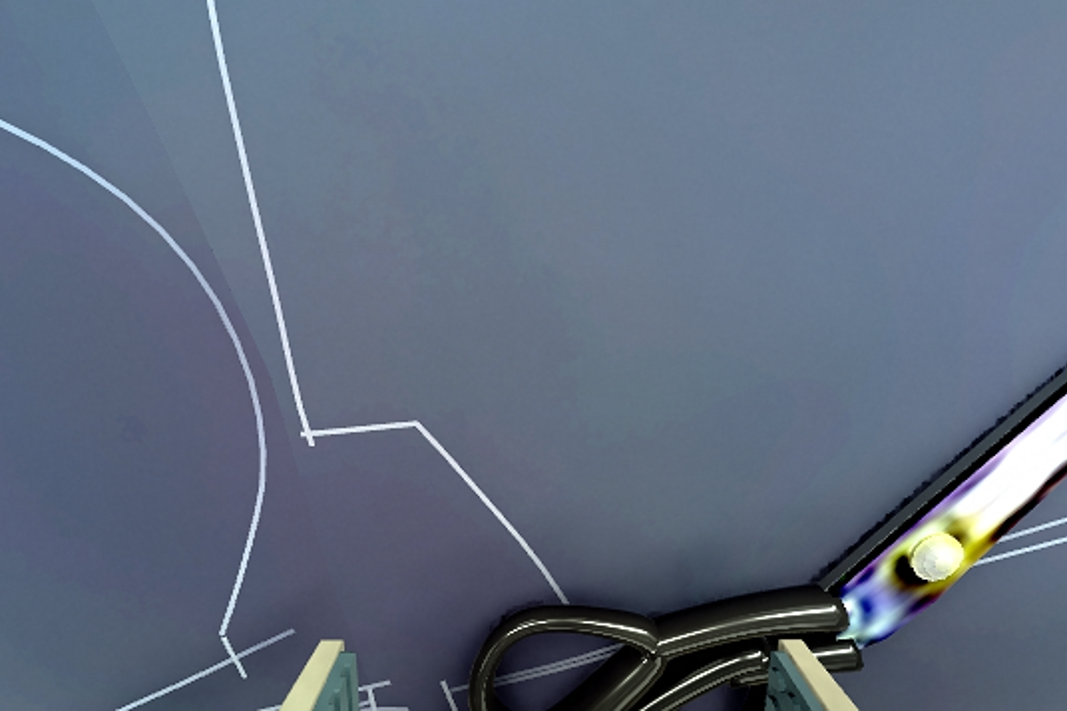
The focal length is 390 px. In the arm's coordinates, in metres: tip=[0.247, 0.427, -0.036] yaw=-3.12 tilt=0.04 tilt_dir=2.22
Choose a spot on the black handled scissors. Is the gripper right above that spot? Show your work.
Black handled scissors: pixel (986, 476)
Where the gripper would land: (540, 495)
Gap right in the picture: about 0.144 m
Gap up in the picture: about 0.009 m
Picture right, in the arm's axes = (cos(yaw), sin(yaw)) = (cos(-3.12), sin(-3.12)) = (-1.000, -0.022)
Picture up, in the arm's axes = (-sin(yaw), cos(yaw)) = (0.022, -1.000)
Move = gap right * picture right + gap up * picture up = 0.144 * (-1.000, -0.022) + 0.009 * (0.022, -1.000) = (-0.144, -0.012) m
New position = tip + move = (0.247, 0.427) + (-0.144, -0.012) = (0.103, 0.415) m
Distance to move = sqrt((-0.144)^2 + (-0.012)^2) = 0.144 m
Lined up (within 0.02 m)? 0.144 >= 0.02, so no
